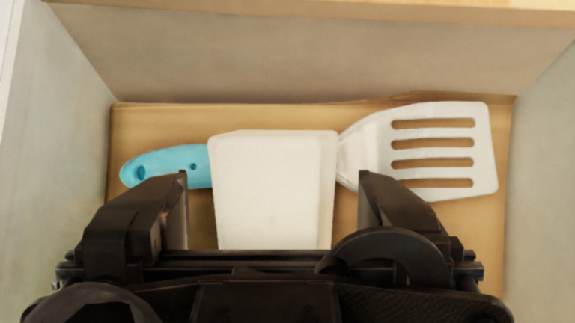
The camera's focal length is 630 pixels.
Prompt: left or right to line up w/ the spot at pixel x=428, y=190?
Response: right

Prompt: left or right to line up w/ the spot at pixel x=205, y=108?
Response: left

Prompt: left or right to line up w/ the spot at pixel x=157, y=167?
Response: left

Prompt: Estimate how much forward motion is left before the fingertips come level with the spot at pixel x=428, y=190.
Response: about 2.6 cm

Prompt: The spot at pixel x=205, y=108 — how far ahead of the fingertips along the approach axis?
Response: about 4.8 cm

Prompt: Suppose you drive the end effector forward by 8 cm. Would you still come up short of the spot at pixel x=157, y=167?
Response: no

